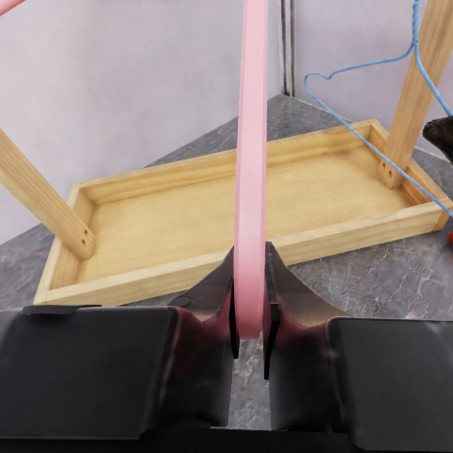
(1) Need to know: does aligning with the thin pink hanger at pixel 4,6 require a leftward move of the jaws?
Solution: yes
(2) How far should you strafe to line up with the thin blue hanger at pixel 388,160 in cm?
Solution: right by 16.7 cm
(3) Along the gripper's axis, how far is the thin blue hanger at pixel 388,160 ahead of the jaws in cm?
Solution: 20.8 cm
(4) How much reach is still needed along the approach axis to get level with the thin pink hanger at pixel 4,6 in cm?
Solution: 7.1 cm
